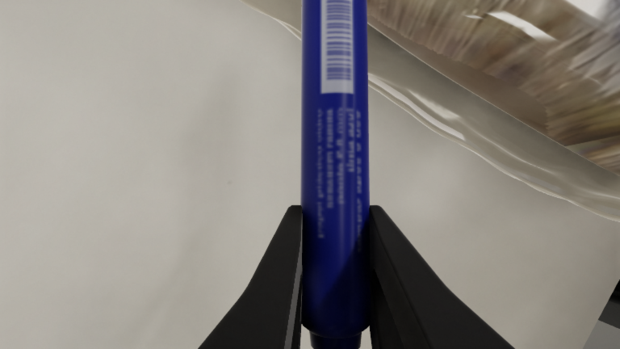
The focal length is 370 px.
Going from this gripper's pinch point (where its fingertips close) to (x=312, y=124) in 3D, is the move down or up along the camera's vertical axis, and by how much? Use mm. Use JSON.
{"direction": "up", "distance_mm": 24}

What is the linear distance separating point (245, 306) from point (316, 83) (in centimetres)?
5.2

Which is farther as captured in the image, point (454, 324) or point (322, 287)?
point (322, 287)

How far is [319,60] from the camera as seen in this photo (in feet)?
0.282

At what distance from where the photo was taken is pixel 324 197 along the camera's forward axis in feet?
0.273

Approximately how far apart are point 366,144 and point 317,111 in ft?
0.046

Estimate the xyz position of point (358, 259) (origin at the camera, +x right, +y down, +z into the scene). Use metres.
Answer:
(0.011, 0.019, 0.083)

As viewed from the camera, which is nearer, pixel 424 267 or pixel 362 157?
pixel 424 267

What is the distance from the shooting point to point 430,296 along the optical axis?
0.189 ft

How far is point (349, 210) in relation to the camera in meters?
0.083

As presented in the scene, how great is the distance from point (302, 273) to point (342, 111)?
0.127ft

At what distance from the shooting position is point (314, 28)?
0.087 m

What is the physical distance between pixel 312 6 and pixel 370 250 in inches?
2.33

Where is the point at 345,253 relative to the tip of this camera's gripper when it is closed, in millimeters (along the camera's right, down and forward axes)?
(2, 5, -13)

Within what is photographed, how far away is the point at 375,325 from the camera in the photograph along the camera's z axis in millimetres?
82

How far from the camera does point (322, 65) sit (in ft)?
0.280

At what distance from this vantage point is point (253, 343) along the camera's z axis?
0.159ft

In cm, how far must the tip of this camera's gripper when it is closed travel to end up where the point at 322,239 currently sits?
1.3

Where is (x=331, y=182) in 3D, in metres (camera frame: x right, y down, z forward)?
(0.005, 0.002, 0.083)

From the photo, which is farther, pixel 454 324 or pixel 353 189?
pixel 353 189

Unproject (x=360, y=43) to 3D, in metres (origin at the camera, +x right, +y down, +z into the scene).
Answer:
(0.012, -0.031, 0.087)

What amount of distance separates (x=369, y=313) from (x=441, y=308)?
3.3cm

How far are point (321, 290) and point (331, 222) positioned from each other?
0.050ft

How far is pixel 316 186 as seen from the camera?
3.31 inches
